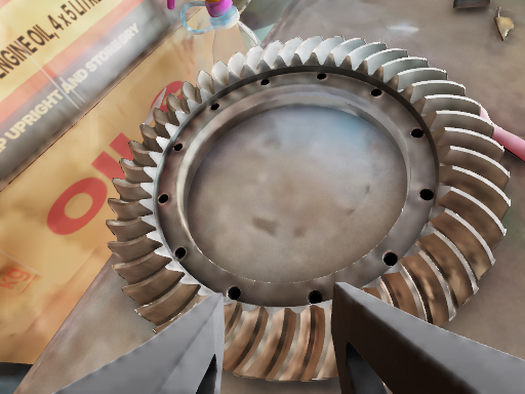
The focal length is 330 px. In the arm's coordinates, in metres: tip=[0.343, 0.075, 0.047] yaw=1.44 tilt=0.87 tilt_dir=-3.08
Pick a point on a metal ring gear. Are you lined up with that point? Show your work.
Metal ring gear: at (454, 197)
Going straight down, the gripper lands at: (315, 350)
Gap right in the picture ≈ 0.088 m
Gap up in the picture ≈ 0.079 m
Picture right, in the arm's axes = (cos(yaw), sin(yaw)) = (cos(1.44), sin(1.44)) = (0.130, 0.991)
Picture up, in the arm's axes = (-sin(yaw), cos(yaw)) = (-0.991, 0.130)
Move = gap right · picture right + gap up · picture up = 0.088 · (0.130, 0.991) + 0.079 · (-0.991, 0.130) = (-0.067, 0.097) m
New position = tip + move = (0.343, 0.075) + (-0.067, 0.097) = (0.276, 0.172) m
Length of the move = √((-0.067)² + 0.097²) = 0.118 m
Lined up (within 0.02 m)? 0.118 ≥ 0.02, so no
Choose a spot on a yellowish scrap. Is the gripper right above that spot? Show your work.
Yellowish scrap: at (503, 27)
Going straight down, the gripper lands at: (315, 350)
Gap right in the picture ≈ 0.191 m
Gap up in the picture ≈ 0.266 m
Picture right, in the arm's axes = (cos(yaw), sin(yaw)) = (cos(1.44), sin(1.44)) = (0.130, 0.991)
Picture up, in the arm's axes = (-sin(yaw), cos(yaw)) = (-0.991, 0.130)
Move = gap right · picture right + gap up · picture up = 0.191 · (0.130, 0.991) + 0.266 · (-0.991, 0.130) = (-0.239, 0.224) m
New position = tip + move = (0.343, 0.075) + (-0.239, 0.224) = (0.104, 0.299) m
Length of the move = √((-0.239)² + 0.224²) = 0.328 m
Lined up (within 0.02 m)? 0.328 ≥ 0.02, so no
